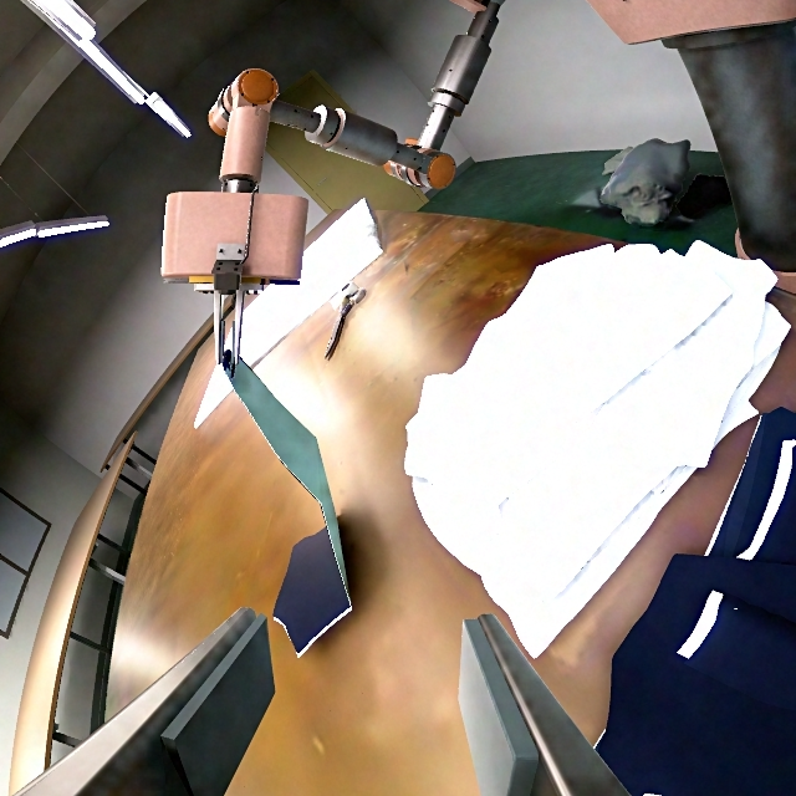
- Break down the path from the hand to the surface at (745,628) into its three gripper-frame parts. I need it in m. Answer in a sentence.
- From the current fingertip position, the surface at (745,628) is reached by moving 0.246 m right, 0.093 m down and 0.112 m forward.
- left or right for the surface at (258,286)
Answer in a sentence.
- Aligning the TCP with the surface at (258,286) requires a shift to the left.
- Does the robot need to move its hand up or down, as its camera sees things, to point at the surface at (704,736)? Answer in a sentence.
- Pointing the TCP at the surface at (704,736) means moving it in the image down.
